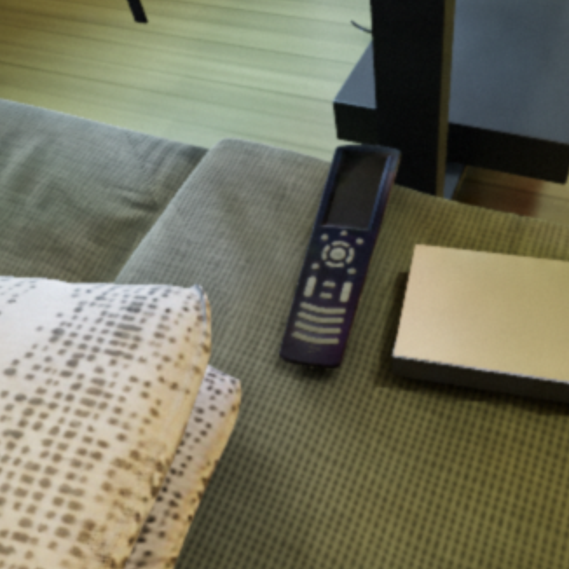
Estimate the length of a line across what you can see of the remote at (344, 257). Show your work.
Actual size ~ 5.7 cm
Endpoints: (307, 246), (369, 264)
Size in the image = sqrt((369 - 307)**2 + (264 - 246)**2) = 65 px
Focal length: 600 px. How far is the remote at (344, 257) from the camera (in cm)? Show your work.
Distance = focal length * actual size / size in the image = 600 * 5.7 / 65 = 52.6 cm
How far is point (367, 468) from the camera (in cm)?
44.8
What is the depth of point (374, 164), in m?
0.561
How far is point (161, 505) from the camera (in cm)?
38.0
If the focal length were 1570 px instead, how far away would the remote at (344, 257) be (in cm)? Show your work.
Distance = focal length * actual size / size in the image = 1570 * 5.7 / 65 = 137.7 cm
